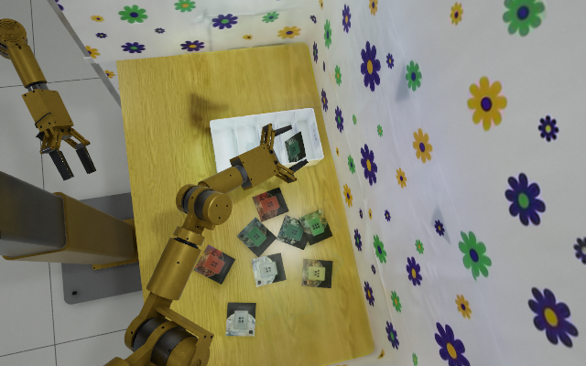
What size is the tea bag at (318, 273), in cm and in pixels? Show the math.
Actual size ≈ 8.8 cm
Endpoints: (302, 272), (332, 274)
Size in pixels = √((332 − 302)² + (274 − 272)²) = 30 px
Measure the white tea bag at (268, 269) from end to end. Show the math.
Actual size ≈ 8.7 cm
Endpoints: (253, 273), (283, 266)
Size in pixels = √((283 − 253)² + (273 − 266)²) = 31 px
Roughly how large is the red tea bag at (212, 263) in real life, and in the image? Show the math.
Actual size ≈ 8.9 cm
Endpoints: (200, 257), (228, 272)
Size in pixels = √((228 − 200)² + (272 − 257)²) = 32 px
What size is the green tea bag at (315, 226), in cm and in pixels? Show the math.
Actual size ≈ 8.6 cm
Endpoints: (310, 213), (321, 240)
Size in pixels = √((321 − 310)² + (240 − 213)²) = 29 px
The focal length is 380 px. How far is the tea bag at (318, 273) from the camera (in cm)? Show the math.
Distance from the camera = focal length × actual size ÷ size in pixels = 380 × 8.8 ÷ 30 = 111.5 cm
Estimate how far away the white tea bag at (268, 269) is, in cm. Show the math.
Distance from the camera = focal length × actual size ÷ size in pixels = 380 × 8.7 ÷ 31 = 106.6 cm
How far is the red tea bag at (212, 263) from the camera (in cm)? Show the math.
Distance from the camera = focal length × actual size ÷ size in pixels = 380 × 8.9 ÷ 32 = 105.7 cm
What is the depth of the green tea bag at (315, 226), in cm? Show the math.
Distance from the camera = focal length × actual size ÷ size in pixels = 380 × 8.6 ÷ 29 = 112.7 cm
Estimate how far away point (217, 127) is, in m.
1.139
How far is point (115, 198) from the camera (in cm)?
175.2
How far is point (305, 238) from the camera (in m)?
1.129
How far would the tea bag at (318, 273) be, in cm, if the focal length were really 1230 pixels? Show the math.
Distance from the camera = focal length × actual size ÷ size in pixels = 1230 × 8.8 ÷ 30 = 360.8 cm
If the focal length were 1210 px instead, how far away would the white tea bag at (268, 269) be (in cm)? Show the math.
Distance from the camera = focal length × actual size ÷ size in pixels = 1210 × 8.7 ÷ 31 = 339.6 cm
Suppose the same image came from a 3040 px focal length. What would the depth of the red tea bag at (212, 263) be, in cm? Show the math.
Distance from the camera = focal length × actual size ÷ size in pixels = 3040 × 8.9 ÷ 32 = 845.5 cm
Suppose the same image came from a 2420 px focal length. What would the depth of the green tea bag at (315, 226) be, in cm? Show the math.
Distance from the camera = focal length × actual size ÷ size in pixels = 2420 × 8.6 ÷ 29 = 717.7 cm
